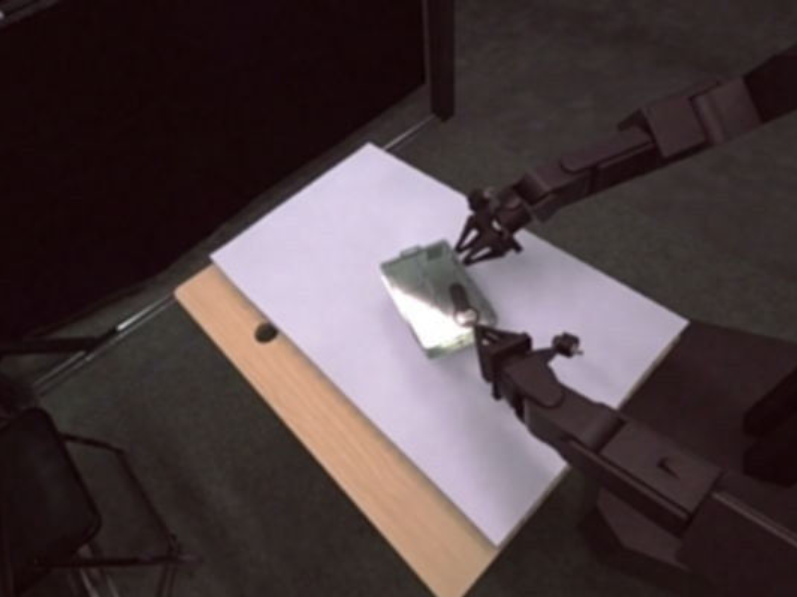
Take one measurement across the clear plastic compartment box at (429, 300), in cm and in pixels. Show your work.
Physical size ≈ 13.5 cm
Edges: (402, 315), (472, 277)
Apparent size = sqrt((472 - 402)^2 + (315 - 277)^2) = 80 px
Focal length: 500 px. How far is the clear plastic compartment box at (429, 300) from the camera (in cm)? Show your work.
Distance from the camera = focal length * physical size / apparent size = 500 * 13.5 / 80 = 84.4 cm
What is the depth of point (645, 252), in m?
1.71
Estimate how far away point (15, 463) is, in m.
1.10
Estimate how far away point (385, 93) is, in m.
2.22
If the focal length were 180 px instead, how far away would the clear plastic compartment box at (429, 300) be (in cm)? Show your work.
Distance from the camera = focal length * physical size / apparent size = 180 * 13.5 / 80 = 30.4 cm
